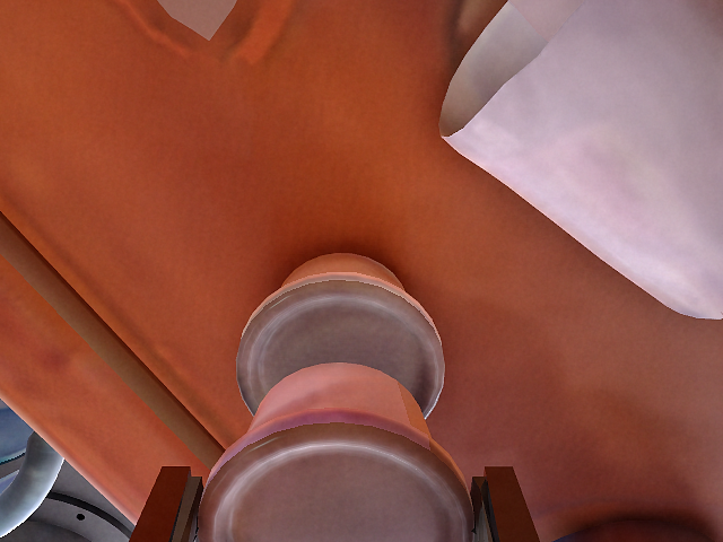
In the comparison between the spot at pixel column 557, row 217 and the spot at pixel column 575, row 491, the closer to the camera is the spot at pixel column 557, row 217.
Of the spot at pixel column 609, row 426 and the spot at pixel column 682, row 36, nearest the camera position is the spot at pixel column 682, row 36.
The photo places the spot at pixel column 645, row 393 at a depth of 19.2 centimeters.
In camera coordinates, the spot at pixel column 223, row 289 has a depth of 17.9 centimeters.
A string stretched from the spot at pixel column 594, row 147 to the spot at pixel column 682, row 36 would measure 2.0 centimeters.
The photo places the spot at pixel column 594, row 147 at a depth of 12.5 centimeters.
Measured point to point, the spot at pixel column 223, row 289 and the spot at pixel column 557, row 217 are 7.6 centimeters apart.
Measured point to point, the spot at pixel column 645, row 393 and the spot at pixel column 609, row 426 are 1.2 centimeters apart.
